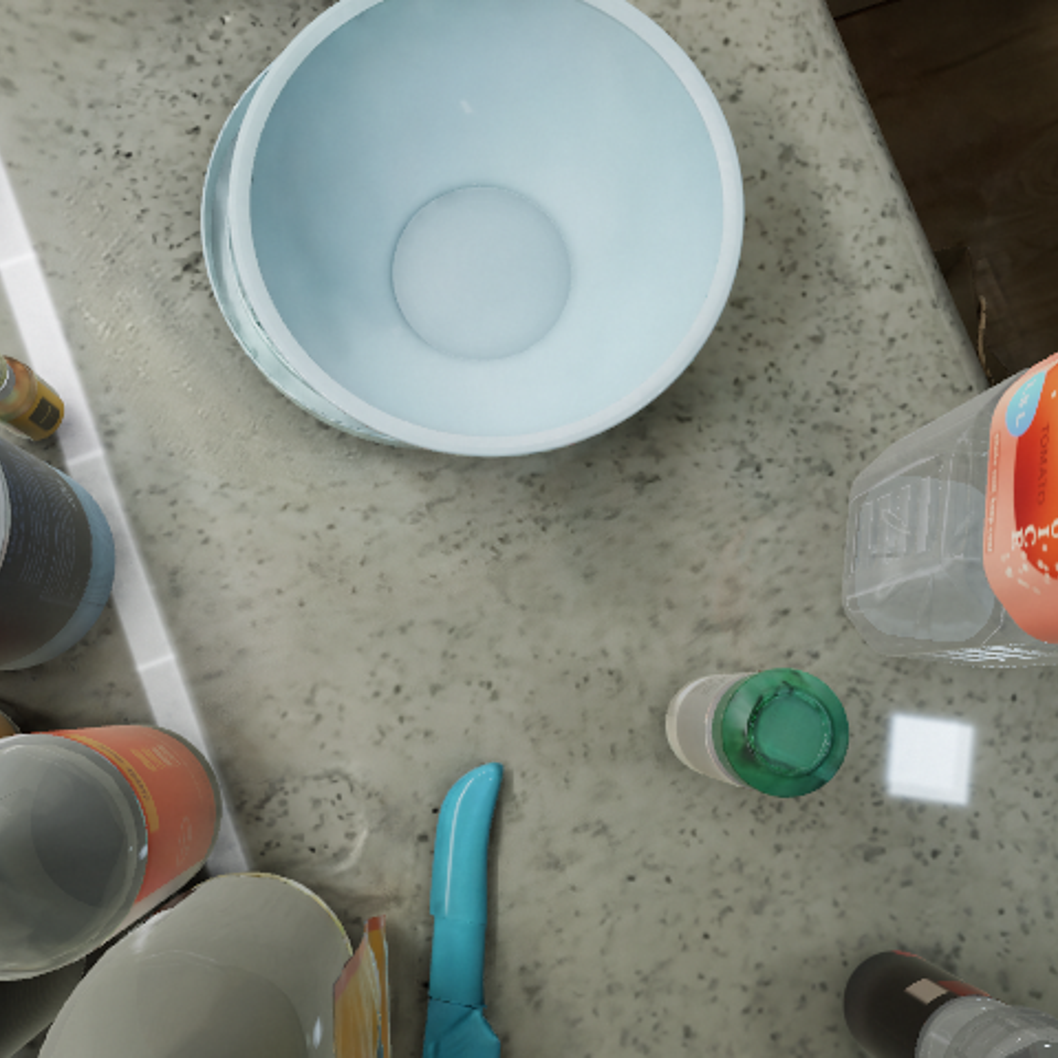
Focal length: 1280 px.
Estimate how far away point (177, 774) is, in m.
0.44
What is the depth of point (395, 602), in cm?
51.9
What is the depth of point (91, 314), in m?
0.53
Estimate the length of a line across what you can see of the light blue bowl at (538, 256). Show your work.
True size ~ 18.3 cm
Edges: (229, 229), (742, 229)
Size in pixels = 742 - 229 = 513 px
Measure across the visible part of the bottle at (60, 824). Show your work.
True size ~ 6.2 cm
Edges: (30, 734), (102, 945)
Size in pixels = sqrt((102 - 30)**2 + (945 - 734)**2) = 223 px
